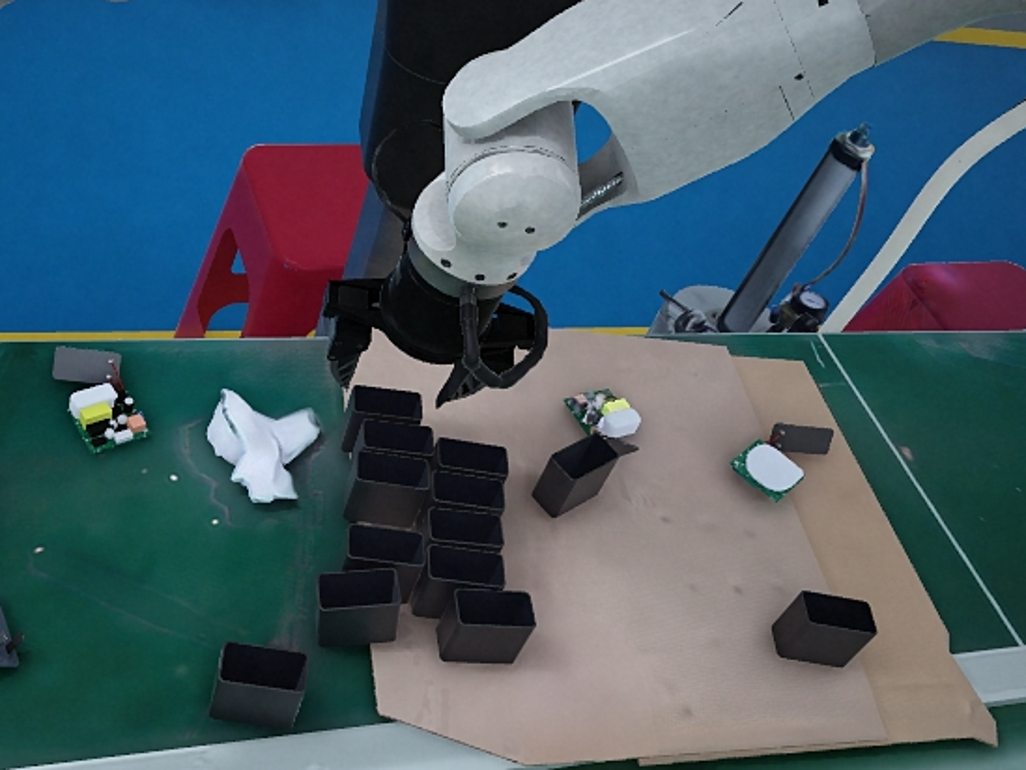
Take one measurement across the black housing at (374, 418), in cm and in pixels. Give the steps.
Actual span ≈ 6.3 cm
Edges: (342, 418), (421, 418)
Span in pixels = 421 - 342 = 79 px
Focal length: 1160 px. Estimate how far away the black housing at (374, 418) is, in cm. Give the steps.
Depth = focal length * actual span / span in pixels = 1160 * 6.3 / 79 = 92.5 cm
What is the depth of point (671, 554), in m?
0.917
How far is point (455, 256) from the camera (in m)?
0.686
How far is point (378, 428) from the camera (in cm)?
88.6
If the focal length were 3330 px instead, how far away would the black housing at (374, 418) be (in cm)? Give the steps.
Depth = focal length * actual span / span in pixels = 3330 * 6.3 / 79 = 265.6 cm
